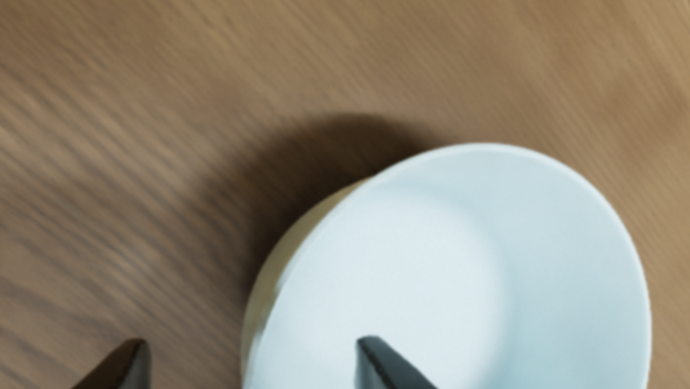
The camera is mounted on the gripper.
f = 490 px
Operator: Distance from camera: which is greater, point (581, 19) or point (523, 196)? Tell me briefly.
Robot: That's point (581, 19).
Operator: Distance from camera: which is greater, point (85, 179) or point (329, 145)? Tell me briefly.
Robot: That's point (329, 145).
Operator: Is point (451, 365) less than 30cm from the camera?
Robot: yes
